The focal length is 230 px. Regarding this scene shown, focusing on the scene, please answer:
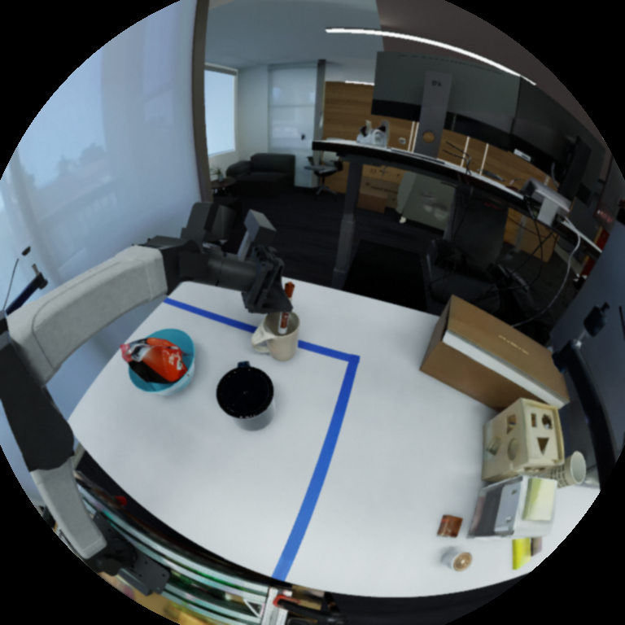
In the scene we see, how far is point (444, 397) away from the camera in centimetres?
47.7

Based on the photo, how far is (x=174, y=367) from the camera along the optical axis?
1.399 feet

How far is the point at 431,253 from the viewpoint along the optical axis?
4.313 ft

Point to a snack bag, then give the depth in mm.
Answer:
(167, 368), 422 mm

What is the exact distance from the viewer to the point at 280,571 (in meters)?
0.21

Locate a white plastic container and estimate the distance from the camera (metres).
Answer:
(503, 495), 0.220 metres

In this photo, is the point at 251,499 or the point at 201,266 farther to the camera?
the point at 251,499

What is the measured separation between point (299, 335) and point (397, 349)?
0.26m

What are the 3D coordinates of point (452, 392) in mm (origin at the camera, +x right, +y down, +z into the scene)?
(349, 199, 486)

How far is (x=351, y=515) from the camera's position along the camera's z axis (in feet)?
0.98

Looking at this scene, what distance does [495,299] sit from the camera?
3.493 ft

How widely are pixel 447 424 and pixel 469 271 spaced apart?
1.22 meters

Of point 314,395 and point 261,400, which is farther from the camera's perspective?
point 314,395

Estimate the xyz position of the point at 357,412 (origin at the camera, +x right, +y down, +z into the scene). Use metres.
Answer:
(0.095, 0.209, 0.455)

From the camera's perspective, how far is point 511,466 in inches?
9.95

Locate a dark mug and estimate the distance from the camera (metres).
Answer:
(233,395), 0.432 metres

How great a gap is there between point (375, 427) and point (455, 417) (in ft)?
0.67

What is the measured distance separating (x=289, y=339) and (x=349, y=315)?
24.8 centimetres

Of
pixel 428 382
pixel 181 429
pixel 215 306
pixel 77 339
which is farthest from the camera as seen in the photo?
pixel 215 306

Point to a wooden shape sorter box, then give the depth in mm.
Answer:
(498,455), 307 mm

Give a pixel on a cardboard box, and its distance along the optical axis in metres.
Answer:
(465, 354), 0.422 metres

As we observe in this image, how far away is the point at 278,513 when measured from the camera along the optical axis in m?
0.30
